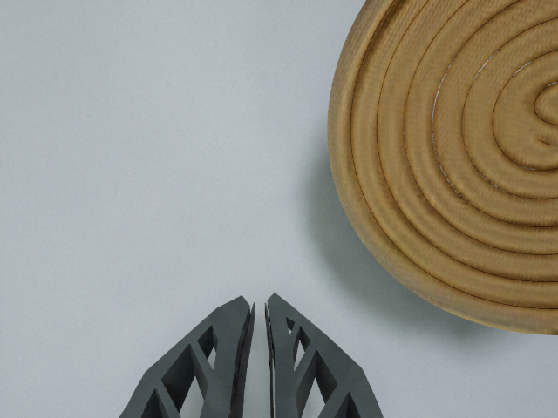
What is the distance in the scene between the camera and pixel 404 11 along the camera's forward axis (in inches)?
4.43

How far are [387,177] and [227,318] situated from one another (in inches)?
2.39

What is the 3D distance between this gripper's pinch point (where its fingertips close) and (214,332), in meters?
0.021

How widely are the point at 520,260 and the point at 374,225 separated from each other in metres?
0.040

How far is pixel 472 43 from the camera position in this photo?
0.108m

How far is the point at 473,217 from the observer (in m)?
0.115

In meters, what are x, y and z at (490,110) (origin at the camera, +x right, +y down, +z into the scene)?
(0.056, -0.026, 0.109)

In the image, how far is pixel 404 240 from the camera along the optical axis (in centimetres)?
12.2

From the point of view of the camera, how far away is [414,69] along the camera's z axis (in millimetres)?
114

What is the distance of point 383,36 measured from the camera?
4.53 inches

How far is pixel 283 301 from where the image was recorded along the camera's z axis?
0.406 ft

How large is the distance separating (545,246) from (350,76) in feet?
0.229

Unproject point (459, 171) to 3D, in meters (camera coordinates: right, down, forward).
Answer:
(0.049, -0.010, 0.114)

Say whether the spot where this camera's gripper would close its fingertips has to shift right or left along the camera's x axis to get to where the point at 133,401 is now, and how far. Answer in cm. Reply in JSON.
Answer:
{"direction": "left", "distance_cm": 2.4}

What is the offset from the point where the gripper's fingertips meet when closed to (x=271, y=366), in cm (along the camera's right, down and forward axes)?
(0.4, 0.6, -3.3)

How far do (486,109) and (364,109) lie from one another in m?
0.032

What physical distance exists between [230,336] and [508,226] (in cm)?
8.0

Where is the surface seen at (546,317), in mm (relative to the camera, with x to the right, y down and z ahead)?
(72, 29, 113)

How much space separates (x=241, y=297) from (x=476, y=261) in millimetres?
69

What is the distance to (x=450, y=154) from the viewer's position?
0.114 meters

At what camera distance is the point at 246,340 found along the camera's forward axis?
0.112 metres
